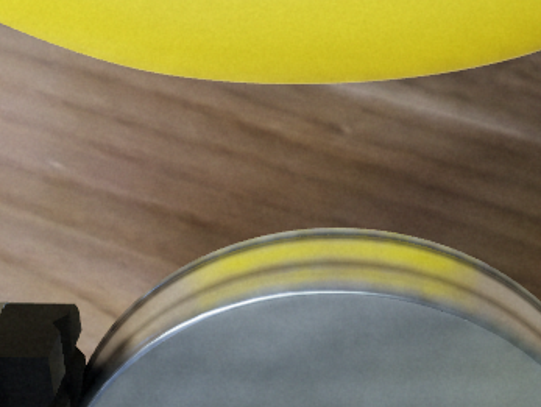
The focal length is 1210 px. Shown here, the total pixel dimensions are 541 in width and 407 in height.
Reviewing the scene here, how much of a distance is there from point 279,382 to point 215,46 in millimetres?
64

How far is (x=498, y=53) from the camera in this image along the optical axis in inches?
7.86

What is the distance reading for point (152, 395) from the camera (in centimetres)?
16.6

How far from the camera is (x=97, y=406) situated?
0.548ft

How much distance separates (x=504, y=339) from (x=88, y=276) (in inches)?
4.83

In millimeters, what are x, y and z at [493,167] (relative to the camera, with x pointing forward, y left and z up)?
(243, -45, 7)

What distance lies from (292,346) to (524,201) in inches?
3.92

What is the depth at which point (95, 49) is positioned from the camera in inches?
8.19

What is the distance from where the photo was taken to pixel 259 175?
247mm

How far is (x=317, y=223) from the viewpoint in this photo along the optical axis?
25.0 centimetres

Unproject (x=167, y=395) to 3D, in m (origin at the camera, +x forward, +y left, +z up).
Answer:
(0.165, 0.014, -0.026)

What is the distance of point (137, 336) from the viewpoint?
0.17 m

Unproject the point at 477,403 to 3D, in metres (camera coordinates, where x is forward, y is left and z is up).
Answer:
(0.163, -0.028, -0.027)

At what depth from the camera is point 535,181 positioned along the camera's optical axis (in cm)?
24.3

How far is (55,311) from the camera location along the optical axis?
0.568 ft
